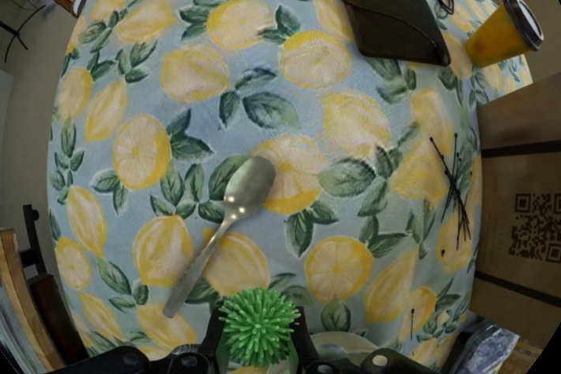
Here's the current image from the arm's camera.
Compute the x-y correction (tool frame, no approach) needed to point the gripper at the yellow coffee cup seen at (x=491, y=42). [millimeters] Right: 305mm, up: 246mm
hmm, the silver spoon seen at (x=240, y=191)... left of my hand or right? Left
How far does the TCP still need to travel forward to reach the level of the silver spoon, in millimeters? 110mm
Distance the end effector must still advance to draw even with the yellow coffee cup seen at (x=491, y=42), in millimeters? 65mm
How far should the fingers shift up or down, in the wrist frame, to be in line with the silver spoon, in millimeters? Up: 59mm
